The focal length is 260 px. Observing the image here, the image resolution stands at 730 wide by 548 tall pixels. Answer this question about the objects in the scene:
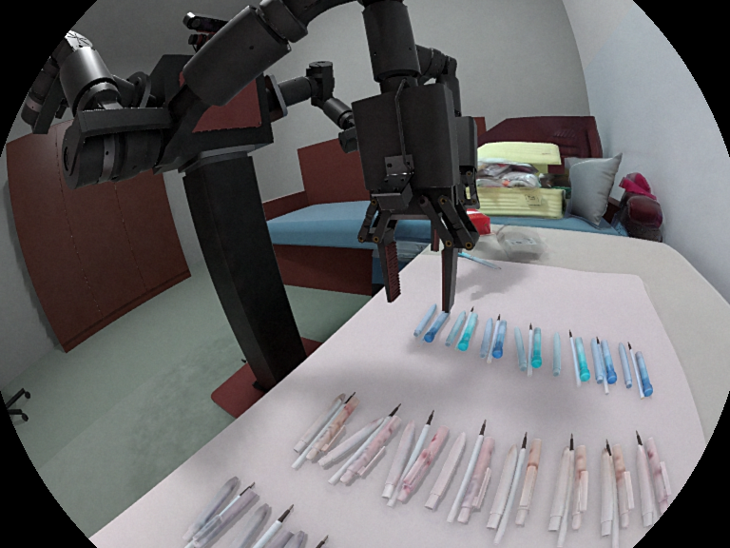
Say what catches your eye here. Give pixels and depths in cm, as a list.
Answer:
- pen refill [508,509]: 12.2 cm

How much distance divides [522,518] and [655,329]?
1.196 ft

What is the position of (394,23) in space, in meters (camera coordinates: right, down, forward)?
(0.028, -0.231, 0.164)

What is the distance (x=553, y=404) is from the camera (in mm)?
202

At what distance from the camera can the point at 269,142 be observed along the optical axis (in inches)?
25.35

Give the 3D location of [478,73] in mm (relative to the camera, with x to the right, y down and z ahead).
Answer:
(809, -1425, 1377)

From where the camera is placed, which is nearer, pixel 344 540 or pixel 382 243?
pixel 344 540

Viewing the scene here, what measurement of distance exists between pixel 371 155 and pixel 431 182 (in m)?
0.07

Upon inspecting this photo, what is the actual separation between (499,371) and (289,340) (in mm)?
655

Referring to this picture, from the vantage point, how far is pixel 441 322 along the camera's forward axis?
0.36 m

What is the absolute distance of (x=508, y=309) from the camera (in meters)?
0.37

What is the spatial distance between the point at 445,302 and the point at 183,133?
0.36m

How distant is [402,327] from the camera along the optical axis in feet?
1.26

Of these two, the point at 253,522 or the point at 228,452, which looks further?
the point at 228,452

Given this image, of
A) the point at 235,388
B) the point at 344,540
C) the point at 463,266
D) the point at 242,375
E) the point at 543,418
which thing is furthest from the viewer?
the point at 242,375

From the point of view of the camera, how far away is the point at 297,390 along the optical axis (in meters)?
0.29

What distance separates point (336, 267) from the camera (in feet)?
4.85

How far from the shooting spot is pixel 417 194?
9.41 inches
